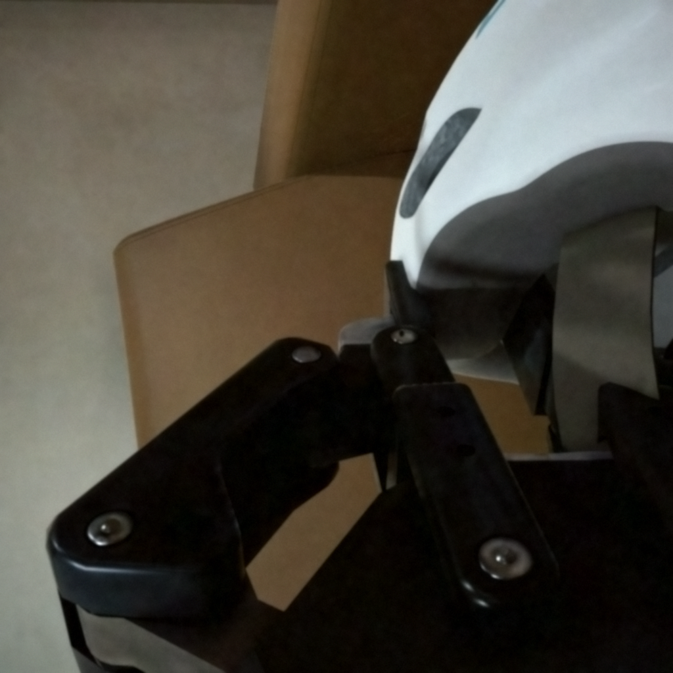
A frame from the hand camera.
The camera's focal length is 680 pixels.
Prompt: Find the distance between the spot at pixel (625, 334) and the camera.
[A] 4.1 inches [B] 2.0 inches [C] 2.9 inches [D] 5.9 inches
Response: A

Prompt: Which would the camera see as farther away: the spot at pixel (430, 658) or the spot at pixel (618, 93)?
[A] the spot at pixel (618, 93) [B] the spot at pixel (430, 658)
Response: A

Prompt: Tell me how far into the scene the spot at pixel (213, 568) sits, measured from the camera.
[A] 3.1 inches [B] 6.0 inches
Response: A

